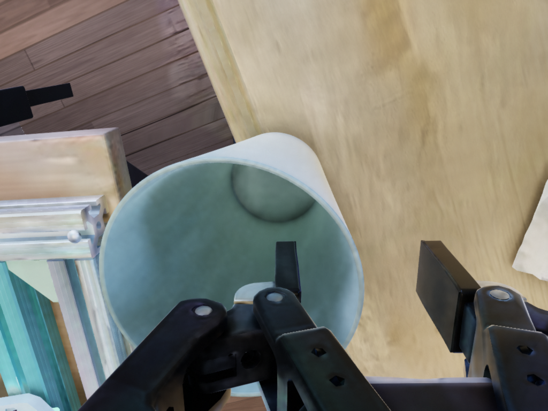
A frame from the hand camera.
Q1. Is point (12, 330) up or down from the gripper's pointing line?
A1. Down.

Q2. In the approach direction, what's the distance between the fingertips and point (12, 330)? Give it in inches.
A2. Approximately 6.6 in.

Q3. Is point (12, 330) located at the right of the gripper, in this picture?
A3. No.

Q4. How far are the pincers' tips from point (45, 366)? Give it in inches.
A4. Approximately 13.3 in.

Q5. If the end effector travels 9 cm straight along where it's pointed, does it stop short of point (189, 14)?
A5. Yes.

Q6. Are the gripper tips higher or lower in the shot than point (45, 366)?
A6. Higher.

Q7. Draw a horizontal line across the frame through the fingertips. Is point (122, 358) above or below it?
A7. Below.

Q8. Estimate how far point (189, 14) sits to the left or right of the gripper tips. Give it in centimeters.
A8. 7.6 cm left.

